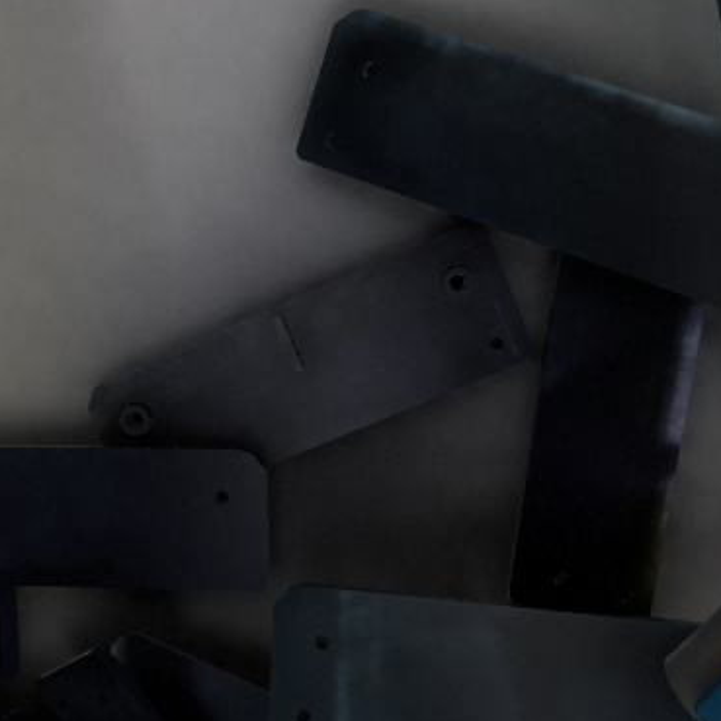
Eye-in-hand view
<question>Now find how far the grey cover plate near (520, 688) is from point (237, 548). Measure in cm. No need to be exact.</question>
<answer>~6 centimeters</answer>
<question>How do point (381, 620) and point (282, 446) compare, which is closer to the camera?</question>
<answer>Closer: point (381, 620)</answer>
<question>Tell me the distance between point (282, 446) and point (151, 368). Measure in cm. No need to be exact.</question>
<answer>Approximately 3 centimeters.</answer>
